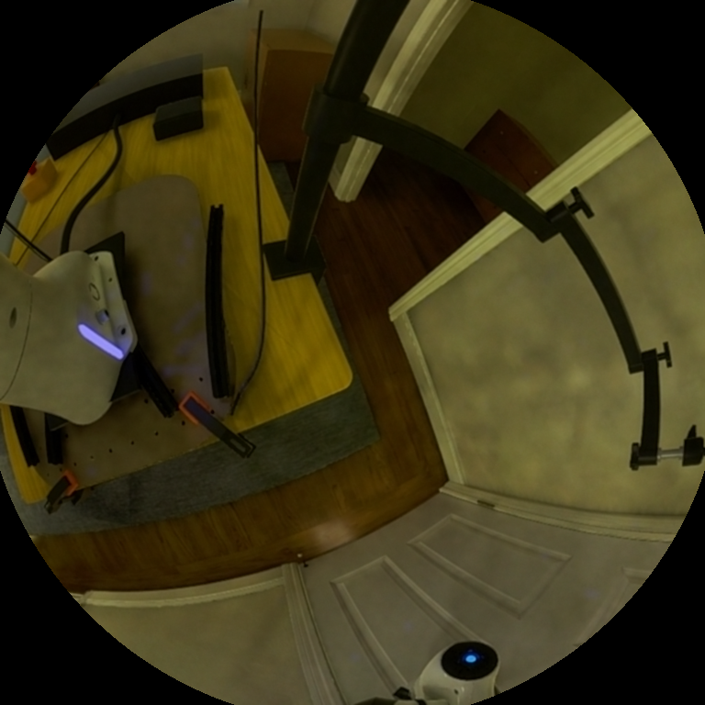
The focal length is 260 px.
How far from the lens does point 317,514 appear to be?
97.4 cm

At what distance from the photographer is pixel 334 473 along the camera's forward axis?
3.427 feet

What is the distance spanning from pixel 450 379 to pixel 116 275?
1108 mm

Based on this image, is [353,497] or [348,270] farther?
[348,270]

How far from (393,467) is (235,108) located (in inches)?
57.55

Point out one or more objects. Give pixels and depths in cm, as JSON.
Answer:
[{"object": "small computer", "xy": [190, 120], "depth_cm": 29.9}]

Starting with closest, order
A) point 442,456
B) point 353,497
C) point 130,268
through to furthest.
point 130,268 < point 353,497 < point 442,456

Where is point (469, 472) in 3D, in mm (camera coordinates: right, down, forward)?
(560, 574, 1047)

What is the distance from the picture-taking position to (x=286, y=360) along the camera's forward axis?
30.4 centimetres

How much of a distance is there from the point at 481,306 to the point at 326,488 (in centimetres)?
96.5

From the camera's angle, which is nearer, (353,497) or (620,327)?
(620,327)

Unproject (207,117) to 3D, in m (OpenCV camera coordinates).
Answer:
(-0.343, -0.553, 0.350)

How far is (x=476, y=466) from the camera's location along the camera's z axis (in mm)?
992

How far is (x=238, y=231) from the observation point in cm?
31.9

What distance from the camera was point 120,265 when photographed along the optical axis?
21.8 centimetres

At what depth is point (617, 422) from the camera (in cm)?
39.9

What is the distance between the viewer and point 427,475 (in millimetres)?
1177

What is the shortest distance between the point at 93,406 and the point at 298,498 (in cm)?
98.9
